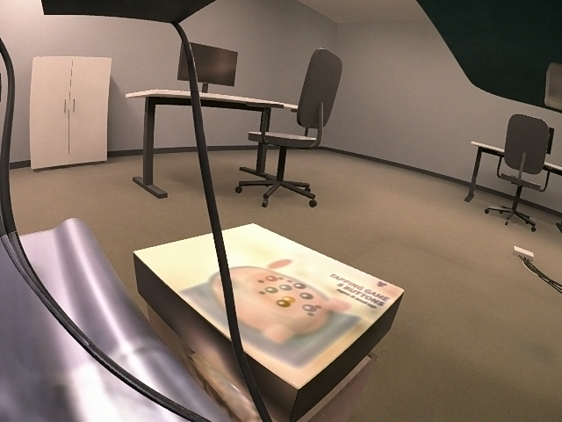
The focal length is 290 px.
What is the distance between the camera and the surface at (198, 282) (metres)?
0.284m or so.
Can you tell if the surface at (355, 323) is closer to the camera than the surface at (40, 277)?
yes
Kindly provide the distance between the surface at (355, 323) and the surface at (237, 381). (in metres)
The distance is about 0.119m.
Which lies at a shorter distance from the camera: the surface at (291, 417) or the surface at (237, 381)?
The surface at (291, 417), I think.
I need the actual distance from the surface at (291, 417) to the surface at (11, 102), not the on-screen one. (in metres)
~0.345m
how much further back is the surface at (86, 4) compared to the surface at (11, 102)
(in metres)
About 0.039m.
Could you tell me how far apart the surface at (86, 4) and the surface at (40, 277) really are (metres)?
About 0.375m apart.
